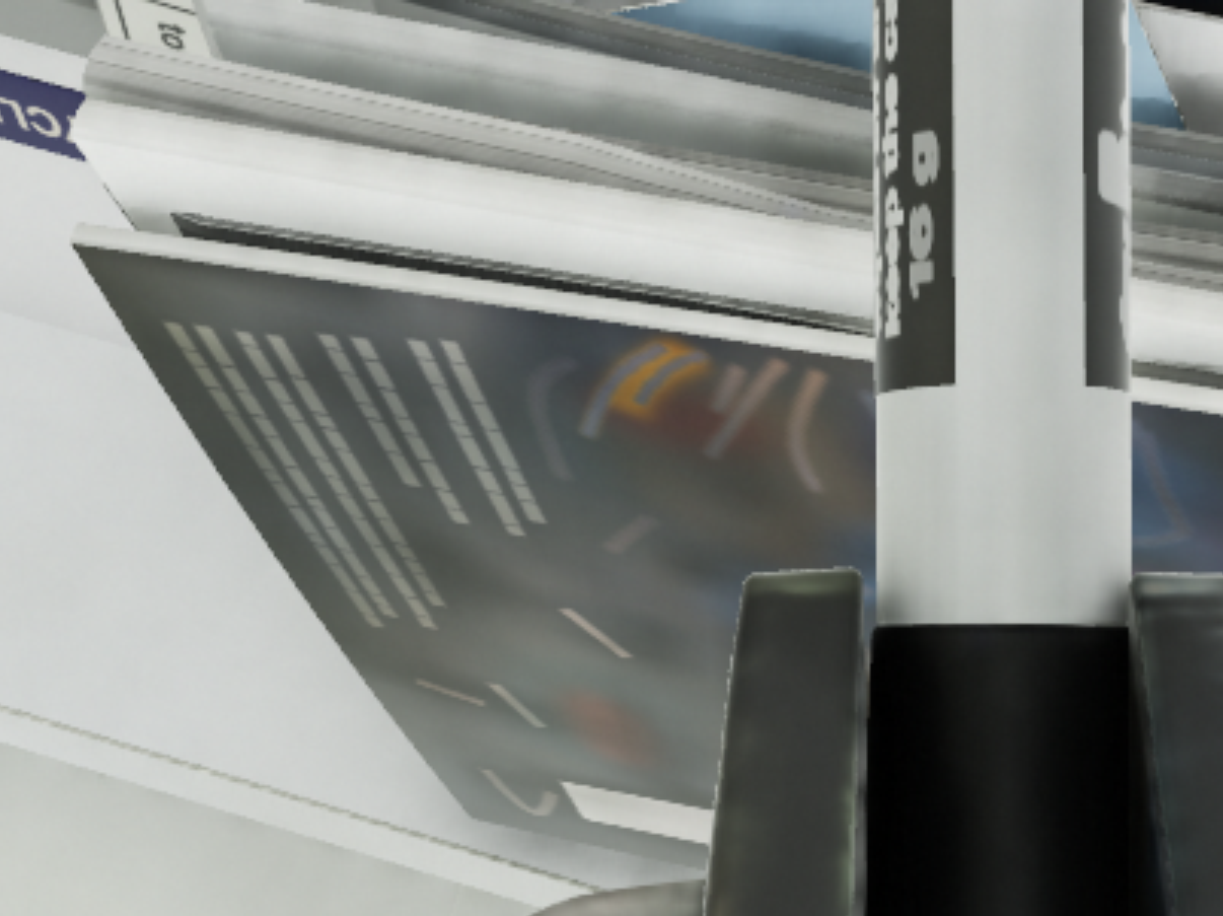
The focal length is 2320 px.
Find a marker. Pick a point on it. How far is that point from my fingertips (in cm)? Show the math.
Where the fingertips would meet: pixel (991, 698), depth ≈ 14.6 cm
Marker: pixel (975, 521), depth ≈ 13.6 cm
Forward = object depth − fingertip depth = 13.6 − 14.6 = -1.0 cm
Right of the fingertips ≈ -0.1 cm
Down from the fingertips ≈ -1.1 cm
Distance = √(forward² + right² + down²) = √((-1.0)² + (-0.1)² + (-1.1)²) = 1.5 cm
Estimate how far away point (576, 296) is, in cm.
31.3
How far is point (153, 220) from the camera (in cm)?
33.8
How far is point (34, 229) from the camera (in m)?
0.553
